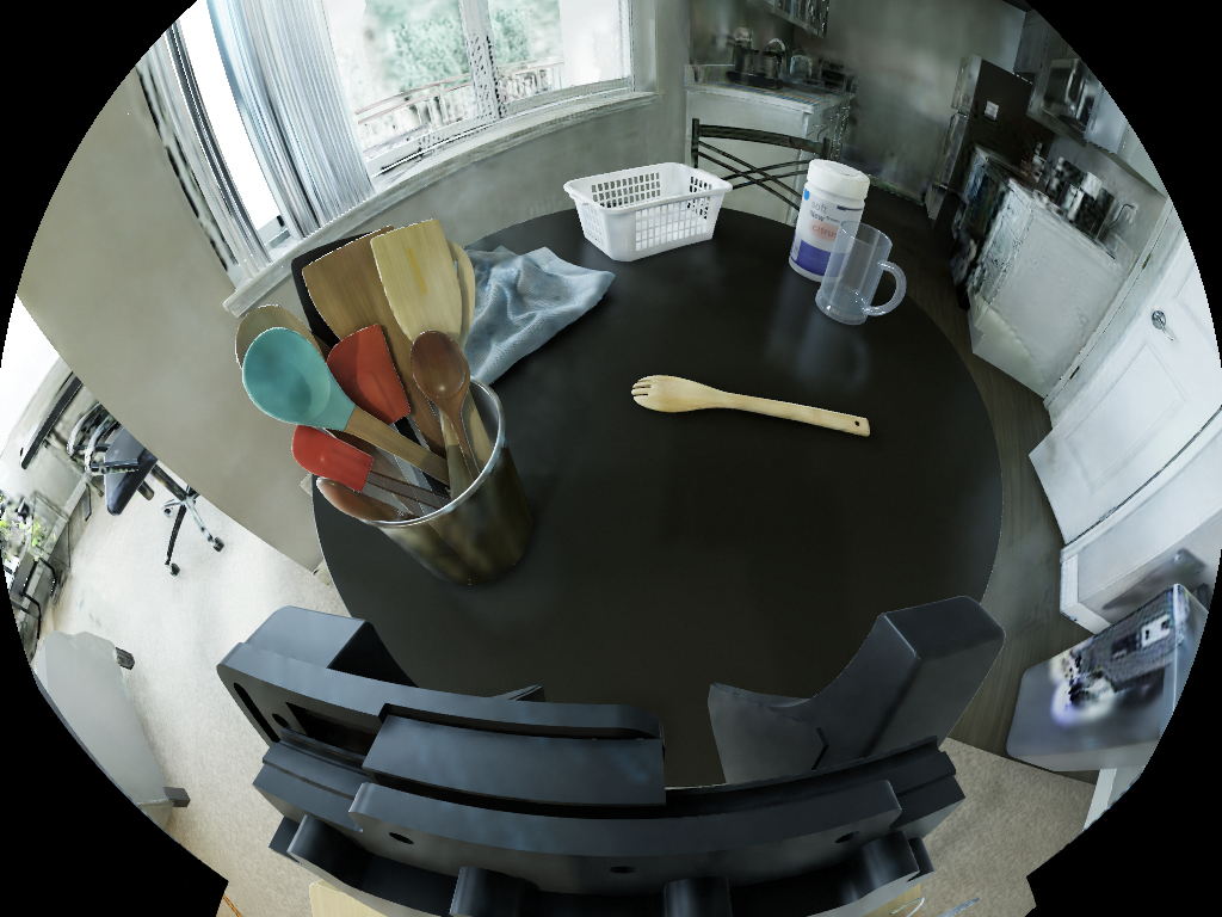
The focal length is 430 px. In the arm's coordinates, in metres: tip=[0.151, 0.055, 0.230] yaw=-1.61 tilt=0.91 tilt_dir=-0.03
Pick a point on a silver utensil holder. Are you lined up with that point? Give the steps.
Silver utensil holder: at (452, 541)
Where the gripper would land if it went straight down: (629, 704)
Offset right in the picture ≈ -0.131 m
Offset up in the picture ≈ 0.110 m
Picture right, in the arm's axes = (cos(yaw), sin(yaw)) = (cos(-1.61), sin(-1.61)) = (-0.039, -0.999)
Picture up, in the arm's axes = (-sin(yaw), cos(yaw)) = (0.999, -0.039)
Move = offset right * picture right + offset up * picture up = -0.131 * (-0.039, -0.999) + 0.110 * (0.999, -0.039) = (0.115, 0.127) m
Target = tip + move = (0.151, 0.055) + (0.115, 0.127) = (0.266, 0.182) m
Length of the move = sqrt(0.115^2 + 0.127^2) = 0.171 m
Lined up (within 0.02 m)? 0.171 >= 0.02, so no
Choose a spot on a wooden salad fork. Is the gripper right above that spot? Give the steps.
Wooden salad fork: at (673, 397)
Where the gripper would land if it went straight down: (629, 704)
Offset right in the picture ≈ 0.057 m
Offset up in the picture ≈ 0.336 m
Picture right, in the arm's axes = (cos(yaw), sin(yaw)) = (cos(-1.61), sin(-1.61)) = (-0.039, -0.999)
Picture up, in the arm's axes = (-sin(yaw), cos(yaw)) = (0.999, -0.039)
Move = offset right * picture right + offset up * picture up = 0.057 * (-0.039, -0.999) + 0.336 * (0.999, -0.039) = (0.333, -0.070) m
Target = tip + move = (0.151, 0.055) + (0.333, -0.070) = (0.484, -0.015) m
Length of the move = sqrt(0.333^2 + (-0.070)^2) = 0.340 m
Lined up (within 0.02 m)? 0.340 >= 0.02, so no
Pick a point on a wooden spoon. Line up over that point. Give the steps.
Wooden spoon: at (444, 382)
Where the gripper would land if it went straight down: (629, 704)
Offset right in the picture ≈ -0.137 m
Offset up in the picture ≈ 0.211 m
Picture right, in the arm's axes = (cos(yaw), sin(yaw)) = (cos(-1.61), sin(-1.61)) = (-0.039, -0.999)
Picture up, in the arm's axes = (-sin(yaw), cos(yaw)) = (0.999, -0.039)
Move = offset right * picture right + offset up * picture up = -0.137 * (-0.039, -0.999) + 0.211 * (0.999, -0.039) = (0.216, 0.129) m
Target = tip + move = (0.151, 0.055) + (0.216, 0.129) = (0.367, 0.184) m
Length of the move = sqrt(0.216^2 + 0.129^2) = 0.252 m
Lined up already (within 0.02 m)? 0.252 >= 0.02, so no
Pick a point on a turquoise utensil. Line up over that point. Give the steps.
Turquoise utensil: at (303, 373)
Where the gripper would land if it went straight down: (629, 704)
Offset right in the picture ≈ -0.222 m
Offset up in the picture ≈ 0.175 m
Picture right, in the arm's axes = (cos(yaw), sin(yaw)) = (cos(-1.61), sin(-1.61)) = (-0.039, -0.999)
Picture up, in the arm's axes = (-sin(yaw), cos(yaw)) = (0.999, -0.039)
Move = offset right * picture right + offset up * picture up = -0.222 * (-0.039, -0.999) + 0.175 * (0.999, -0.039) = (0.183, 0.215) m
Target = tip + move = (0.151, 0.055) + (0.183, 0.215) = (0.334, 0.270) m
Length of the move = sqrt(0.183^2 + 0.215^2) = 0.282 m
Lined up already (within 0.02 m)? 0.282 >= 0.02, so no
